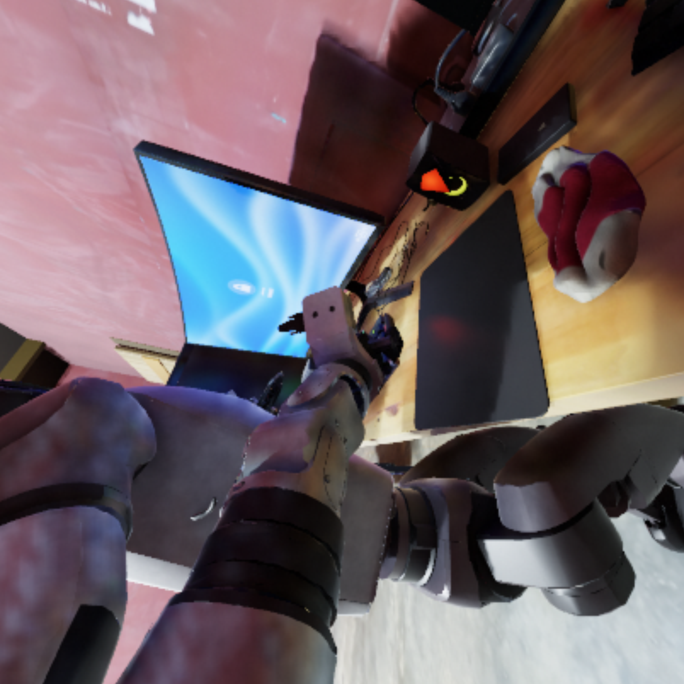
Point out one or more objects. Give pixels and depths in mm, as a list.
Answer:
- small black speaker (458, 174): 344 mm
- curved monitor (266, 254): 571 mm

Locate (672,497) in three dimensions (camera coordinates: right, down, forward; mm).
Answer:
(760, 344, 637)

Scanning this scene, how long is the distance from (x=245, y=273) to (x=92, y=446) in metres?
0.511

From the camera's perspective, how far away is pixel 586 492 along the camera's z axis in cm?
27.1

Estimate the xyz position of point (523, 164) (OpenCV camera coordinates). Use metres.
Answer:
(0.208, -0.204, 0.282)

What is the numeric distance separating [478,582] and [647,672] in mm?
819

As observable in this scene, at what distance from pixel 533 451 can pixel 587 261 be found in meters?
0.231

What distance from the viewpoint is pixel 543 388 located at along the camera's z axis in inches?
8.81

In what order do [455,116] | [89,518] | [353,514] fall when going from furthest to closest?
[455,116], [353,514], [89,518]

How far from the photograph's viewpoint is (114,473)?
175mm

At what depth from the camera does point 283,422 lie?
0.189m

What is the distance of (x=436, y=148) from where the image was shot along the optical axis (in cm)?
32.8

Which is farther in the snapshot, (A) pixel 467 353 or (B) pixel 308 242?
(B) pixel 308 242

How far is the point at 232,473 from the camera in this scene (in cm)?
25.7

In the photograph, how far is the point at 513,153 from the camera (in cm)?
29.6

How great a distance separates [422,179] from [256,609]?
423mm

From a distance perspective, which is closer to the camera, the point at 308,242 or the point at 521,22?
the point at 521,22

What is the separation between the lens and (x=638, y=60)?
0.564 feet
